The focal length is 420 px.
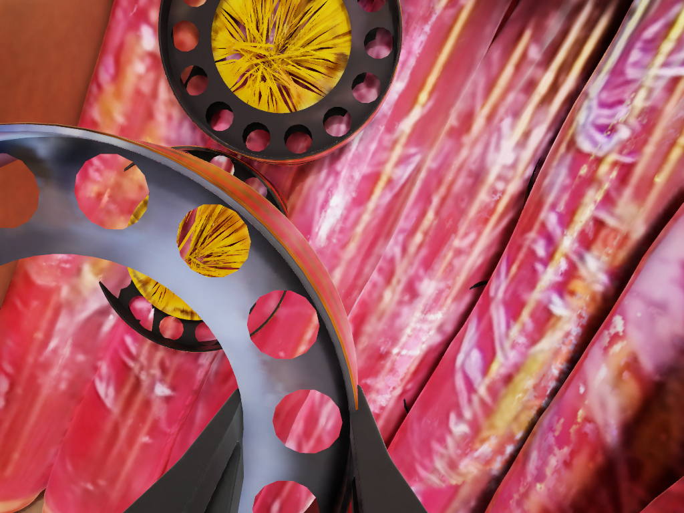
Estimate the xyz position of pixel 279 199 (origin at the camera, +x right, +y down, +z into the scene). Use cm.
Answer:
(-4.7, -4.3, 31.3)

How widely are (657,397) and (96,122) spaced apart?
384mm

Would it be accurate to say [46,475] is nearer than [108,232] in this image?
No

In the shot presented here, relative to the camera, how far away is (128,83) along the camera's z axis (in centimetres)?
30.1

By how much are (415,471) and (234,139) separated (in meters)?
0.262

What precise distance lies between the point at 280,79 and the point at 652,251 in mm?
249

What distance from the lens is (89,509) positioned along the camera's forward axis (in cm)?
36.2

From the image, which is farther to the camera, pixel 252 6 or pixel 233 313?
pixel 252 6

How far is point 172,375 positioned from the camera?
348 millimetres

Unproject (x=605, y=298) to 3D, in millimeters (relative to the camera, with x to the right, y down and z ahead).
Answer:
(151, 24, 238)

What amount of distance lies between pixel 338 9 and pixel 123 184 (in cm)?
20.3

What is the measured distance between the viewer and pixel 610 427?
0.199 meters

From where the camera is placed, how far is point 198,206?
0.369 feet

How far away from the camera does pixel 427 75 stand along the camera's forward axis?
0.294 metres

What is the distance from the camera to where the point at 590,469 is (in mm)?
199

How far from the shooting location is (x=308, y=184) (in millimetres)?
310

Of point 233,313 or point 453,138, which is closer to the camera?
point 233,313
